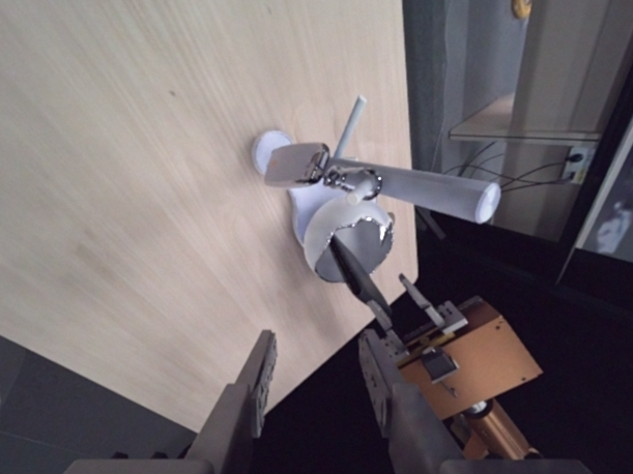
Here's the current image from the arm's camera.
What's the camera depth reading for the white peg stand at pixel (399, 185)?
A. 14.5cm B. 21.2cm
A.

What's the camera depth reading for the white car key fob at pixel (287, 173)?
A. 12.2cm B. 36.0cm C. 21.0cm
C.

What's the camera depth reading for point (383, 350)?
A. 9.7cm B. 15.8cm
A.

